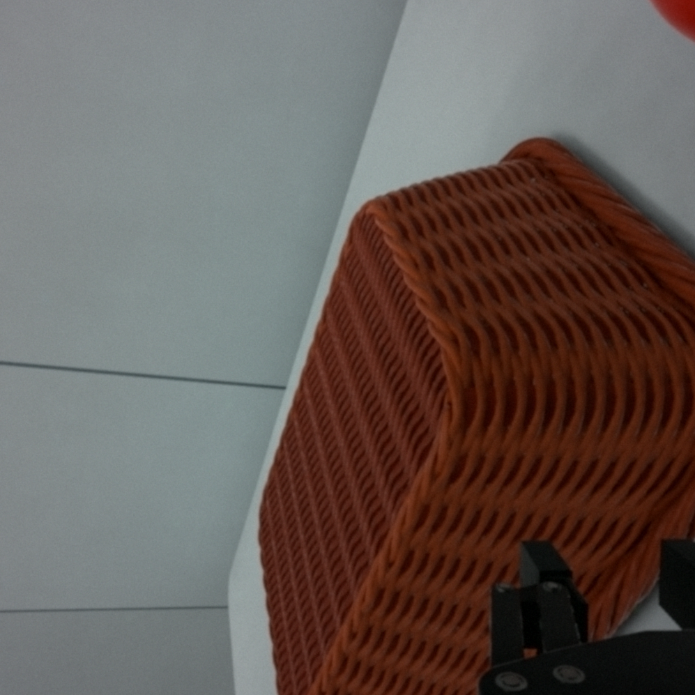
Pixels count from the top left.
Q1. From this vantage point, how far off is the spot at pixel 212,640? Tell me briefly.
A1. Approximately 40.5 inches.

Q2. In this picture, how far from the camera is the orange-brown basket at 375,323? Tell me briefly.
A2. The orange-brown basket at 375,323 sits about 11.1 inches away.

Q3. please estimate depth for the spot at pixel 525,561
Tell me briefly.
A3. 6.9 inches.

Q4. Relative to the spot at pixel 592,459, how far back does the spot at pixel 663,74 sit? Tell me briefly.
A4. It's 2.1 inches farther away.

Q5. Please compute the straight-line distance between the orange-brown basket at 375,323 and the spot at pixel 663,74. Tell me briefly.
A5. Looks like 5.9 inches.

